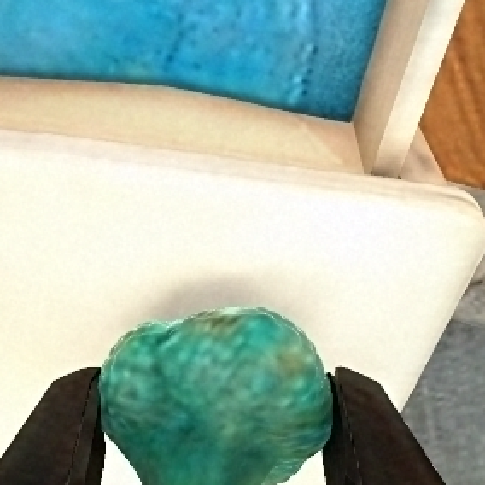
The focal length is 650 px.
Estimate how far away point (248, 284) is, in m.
0.143
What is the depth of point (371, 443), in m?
0.117
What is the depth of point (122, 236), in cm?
13.5
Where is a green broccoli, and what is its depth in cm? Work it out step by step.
Position in the image: (251, 390)
Edges: (128, 460), (322, 365)
Size in pixels = √((322 - 128)² + (460 - 365)²) = 216 px
Physical size ≈ 4.4 cm
Depth = focal length × physical size / size in pixels = 650 × 4.4 / 216 = 13.2 cm
